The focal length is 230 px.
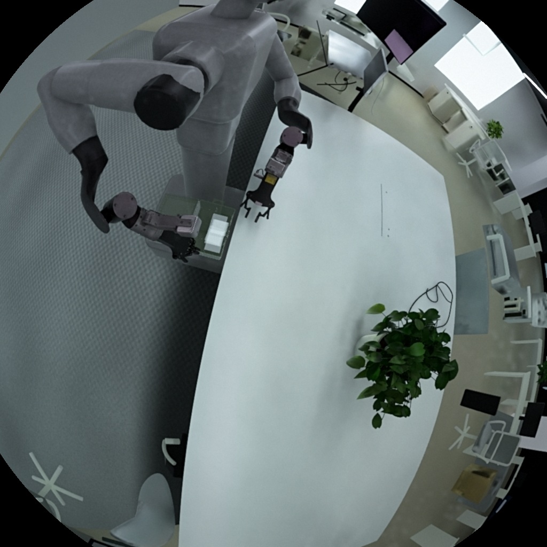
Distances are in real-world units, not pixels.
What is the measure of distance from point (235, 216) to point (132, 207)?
84.0 centimetres

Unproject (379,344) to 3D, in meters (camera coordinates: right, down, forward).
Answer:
(0.281, 0.188, 0.536)

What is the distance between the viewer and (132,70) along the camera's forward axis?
17.1 cm

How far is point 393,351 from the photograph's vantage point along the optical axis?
48.3 centimetres

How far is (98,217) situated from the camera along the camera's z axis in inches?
13.44

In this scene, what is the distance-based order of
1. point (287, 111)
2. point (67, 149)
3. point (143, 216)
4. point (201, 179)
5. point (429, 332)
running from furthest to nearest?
point (201, 179)
point (287, 111)
point (429, 332)
point (143, 216)
point (67, 149)

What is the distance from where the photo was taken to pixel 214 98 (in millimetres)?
323

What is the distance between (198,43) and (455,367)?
3.033 ft

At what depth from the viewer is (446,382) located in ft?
1.432

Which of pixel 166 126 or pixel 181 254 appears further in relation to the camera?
pixel 181 254

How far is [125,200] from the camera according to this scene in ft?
1.224

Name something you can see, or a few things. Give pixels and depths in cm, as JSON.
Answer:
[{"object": "green plant", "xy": [399, 345], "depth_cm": 48.1}]

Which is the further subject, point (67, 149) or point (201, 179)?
point (201, 179)

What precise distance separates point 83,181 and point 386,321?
847mm

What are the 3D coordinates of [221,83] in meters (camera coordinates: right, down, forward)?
(-0.091, -0.332, 0.287)

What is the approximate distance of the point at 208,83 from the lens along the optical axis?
0.237 meters

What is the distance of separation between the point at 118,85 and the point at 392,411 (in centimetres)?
86.5

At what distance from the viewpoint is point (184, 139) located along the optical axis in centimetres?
48.8
